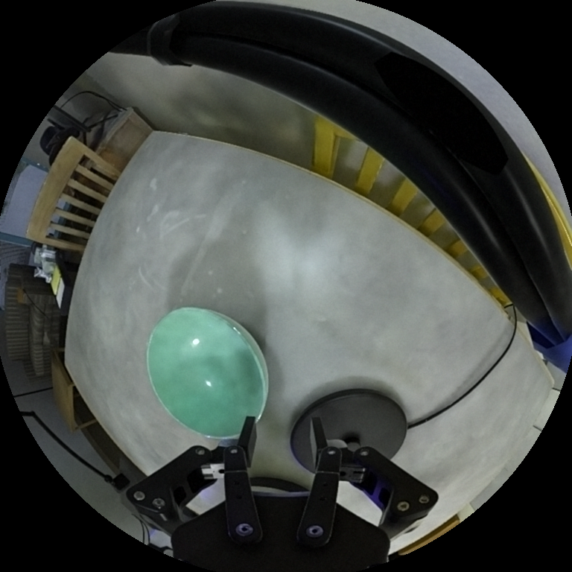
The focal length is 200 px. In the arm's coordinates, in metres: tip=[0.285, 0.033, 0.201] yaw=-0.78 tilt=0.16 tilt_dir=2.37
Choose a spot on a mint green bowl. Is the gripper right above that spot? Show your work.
Mint green bowl: at (214, 382)
Where the gripper would land: (297, 381)
Offset right in the picture ≈ -0.110 m
Offset up in the picture ≈ -0.011 m
Picture right, in the arm's axes = (cos(yaw), sin(yaw)) = (cos(-0.78), sin(-0.78)) = (0.711, -0.703)
Picture up, in the arm's axes = (-sin(yaw), cos(yaw)) = (0.703, 0.711)
Move = offset right × picture right + offset up × picture up = -0.110 × (0.711, -0.703) + (-0.011) × (0.703, 0.711) = (-0.086, 0.070) m
Target = tip + move = (0.285, 0.033) + (-0.086, 0.070) = (0.199, 0.103) m
Length of the move = √((-0.086)² + 0.070²) = 0.111 m
Lined up (within 0.02 m)? 0.111 ≥ 0.02, so no
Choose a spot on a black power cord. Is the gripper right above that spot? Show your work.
Black power cord: at (441, 412)
Where the gripper would land: (297, 381)
Offset right in the picture ≈ 0.208 m
Offset up in the picture ≈ -0.064 m
Picture right, in the arm's axes = (cos(yaw), sin(yaw)) = (cos(-0.78), sin(-0.78)) = (0.711, -0.703)
Picture up, in the arm's axes = (-sin(yaw), cos(yaw)) = (0.703, 0.711)
Move = offset right × picture right + offset up × picture up = 0.208 × (0.711, -0.703) + (-0.064) × (0.703, 0.711) = (0.103, -0.192) m
Target = tip + move = (0.285, 0.033) + (0.103, -0.192) = (0.388, -0.159) m
Length of the move = √(0.103² + (-0.192)²) = 0.218 m
Lined up (within 0.02 m)? 0.218 ≥ 0.02, so no
